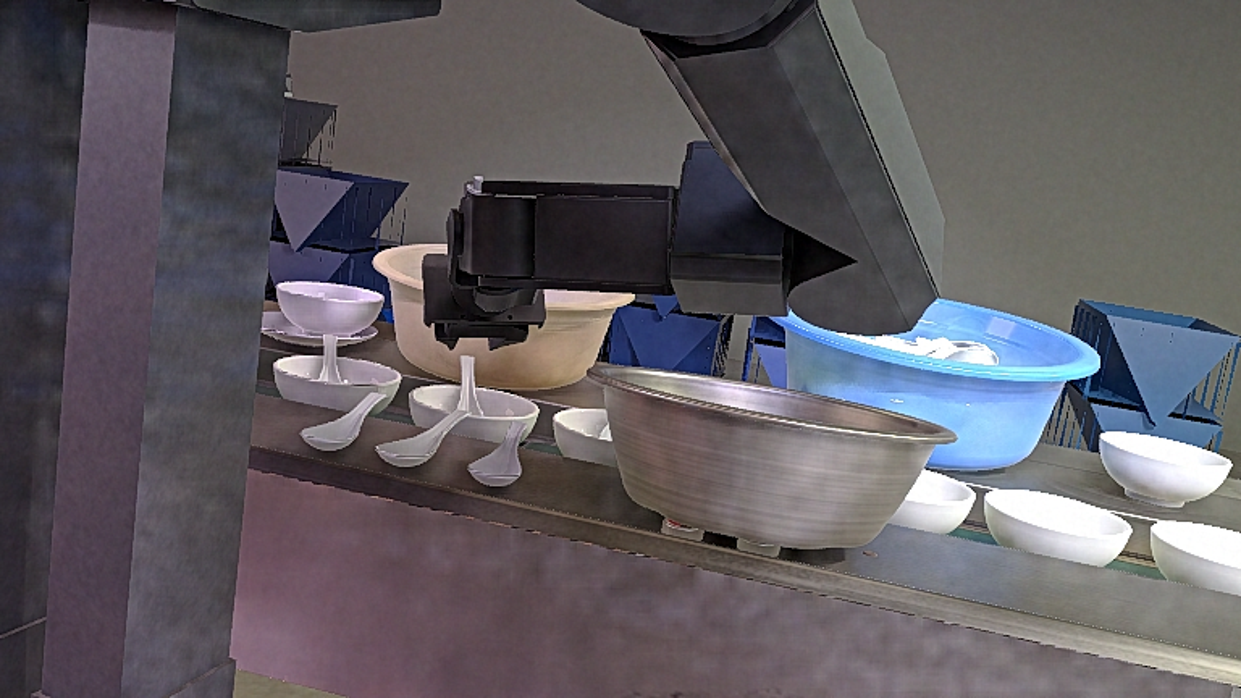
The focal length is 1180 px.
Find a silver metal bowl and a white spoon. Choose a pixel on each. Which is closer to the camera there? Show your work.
Silver metal bowl: pixel (836, 487), depth ~ 73.8 cm
White spoon: pixel (424, 443), depth ~ 91.5 cm
Comparison: 73.8 < 91.5
Closer to the camera: silver metal bowl
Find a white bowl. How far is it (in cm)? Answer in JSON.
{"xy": [1131, 453], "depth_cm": 109.7}
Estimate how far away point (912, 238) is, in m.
0.745
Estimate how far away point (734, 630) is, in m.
0.955
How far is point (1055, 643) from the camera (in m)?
0.712
